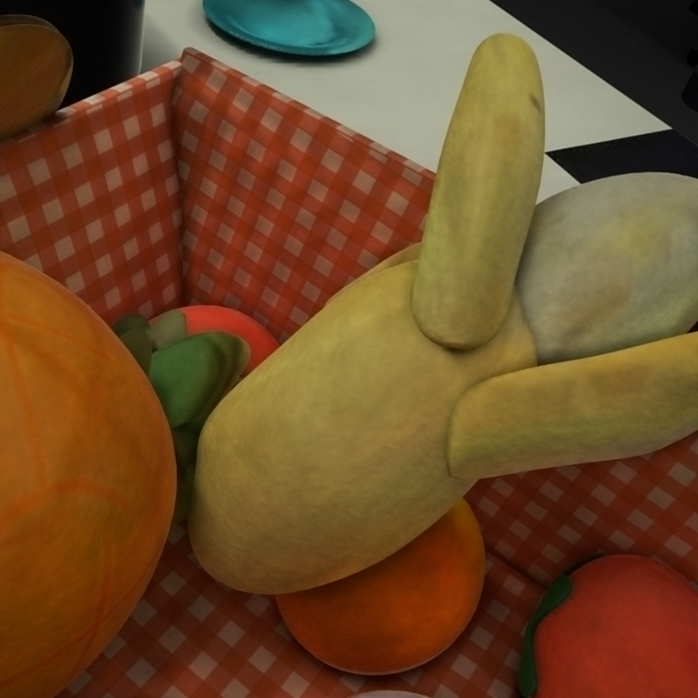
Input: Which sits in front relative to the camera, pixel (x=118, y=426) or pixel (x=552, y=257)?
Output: Pixel (x=118, y=426).
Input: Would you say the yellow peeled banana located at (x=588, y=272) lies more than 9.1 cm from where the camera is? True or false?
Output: True.
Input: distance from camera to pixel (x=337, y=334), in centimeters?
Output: ~14.8 cm.
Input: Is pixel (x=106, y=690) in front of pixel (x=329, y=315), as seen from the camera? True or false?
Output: False.
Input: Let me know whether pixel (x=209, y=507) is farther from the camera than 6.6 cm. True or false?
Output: True.
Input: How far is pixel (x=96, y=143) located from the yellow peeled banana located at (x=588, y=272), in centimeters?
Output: ~13.1 cm.
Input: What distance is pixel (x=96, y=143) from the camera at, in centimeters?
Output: ~20.4 cm.
